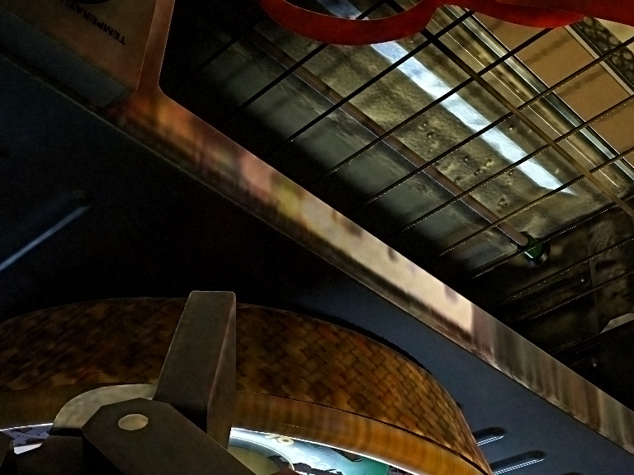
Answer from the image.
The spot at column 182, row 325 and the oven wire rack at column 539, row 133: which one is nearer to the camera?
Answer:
The spot at column 182, row 325 is closest.
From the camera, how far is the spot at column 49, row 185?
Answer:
Close to 10.8in.
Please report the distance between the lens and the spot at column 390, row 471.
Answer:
It's roughly 16.1in from the lens.
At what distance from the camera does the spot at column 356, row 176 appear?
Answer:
It's roughly 22.0in from the lens.
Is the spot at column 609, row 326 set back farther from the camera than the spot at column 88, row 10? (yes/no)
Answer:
yes
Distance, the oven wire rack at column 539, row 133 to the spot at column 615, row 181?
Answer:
I'd say 5.9in.
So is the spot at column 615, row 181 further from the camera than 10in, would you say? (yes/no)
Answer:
yes
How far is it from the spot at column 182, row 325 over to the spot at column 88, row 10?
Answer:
They're about 5.3in apart.
